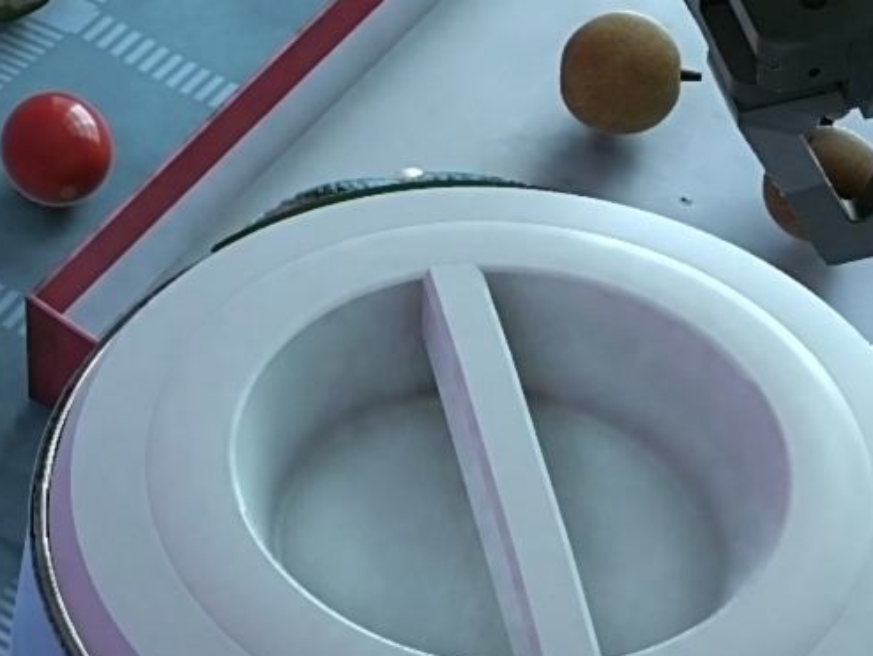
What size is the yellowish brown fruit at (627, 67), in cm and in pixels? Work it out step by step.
Physical size ≈ 2.9 cm
Edges: (576, 119), (666, 29)
Apparent size = √((666 − 576)² + (119 − 29)²) = 127 px
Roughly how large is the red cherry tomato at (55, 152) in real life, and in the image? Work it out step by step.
Physical size ≈ 2.6 cm
Edges: (55, 91), (55, 204)
Apparent size = 204 − 91 = 113 px
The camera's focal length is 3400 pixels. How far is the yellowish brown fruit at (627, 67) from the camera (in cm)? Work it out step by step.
Distance from the camera = focal length × physical size / apparent size = 3400 × 2.9 / 127 = 77.6 cm
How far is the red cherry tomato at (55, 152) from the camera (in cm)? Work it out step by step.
Distance from the camera = focal length × physical size / apparent size = 3400 × 2.6 / 113 = 78.2 cm
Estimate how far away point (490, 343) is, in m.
0.434
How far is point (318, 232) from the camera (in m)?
0.455
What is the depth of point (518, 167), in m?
0.786
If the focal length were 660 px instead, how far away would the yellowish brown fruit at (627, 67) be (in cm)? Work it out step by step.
Distance from the camera = focal length × physical size / apparent size = 660 × 2.9 / 127 = 15.1 cm
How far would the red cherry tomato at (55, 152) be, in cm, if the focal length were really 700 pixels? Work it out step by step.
Distance from the camera = focal length × physical size / apparent size = 700 × 2.6 / 113 = 16.1 cm
